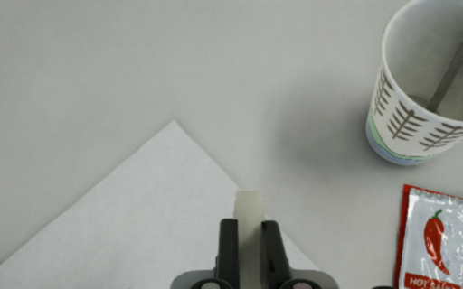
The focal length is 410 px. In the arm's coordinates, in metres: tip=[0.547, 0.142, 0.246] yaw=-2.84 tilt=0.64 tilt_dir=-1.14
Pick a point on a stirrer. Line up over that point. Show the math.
Stirrer: at (437, 101)
Where the gripper would land: (260, 274)
Gap right in the image: about 0.130 m
Gap up in the image: about 0.116 m
Image right, in the arm's axes = (cos(yaw), sin(yaw)) = (cos(-2.84), sin(-2.84)) = (-0.955, -0.297)
Image up, in the arm's axes = (-sin(yaw), cos(yaw)) = (0.297, -0.955)
Move = gap right * image right + gap up * image up = 0.130 * (-0.955, -0.297) + 0.116 * (0.297, -0.955) = (-0.090, -0.149) m
Goal = tip + move = (0.547, 0.142) + (-0.090, -0.149) = (0.457, -0.007) m
Length of the move = sqrt((-0.090)^2 + (-0.149)^2) = 0.174 m
Already lined up (within 0.02 m)? 0.174 >= 0.02, so no
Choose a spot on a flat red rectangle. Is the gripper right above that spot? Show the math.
Flat red rectangle: at (402, 223)
Where the gripper would land: (260, 274)
Gap right in the image: about 0.107 m
Gap up in the image: about 0.036 m
Image right, in the arm's axes = (cos(yaw), sin(yaw)) = (cos(-2.84), sin(-2.84)) = (-0.955, -0.297)
Image up, in the arm's axes = (-sin(yaw), cos(yaw)) = (0.297, -0.955)
Move = gap right * image right + gap up * image up = 0.107 * (-0.955, -0.297) + 0.036 * (0.297, -0.955) = (-0.091, -0.066) m
Goal = tip + move = (0.547, 0.142) + (-0.091, -0.066) = (0.456, 0.076) m
Length of the move = sqrt((-0.091)^2 + (-0.066)^2) = 0.112 m
Lined up (within 0.02 m)? 0.112 >= 0.02, so no
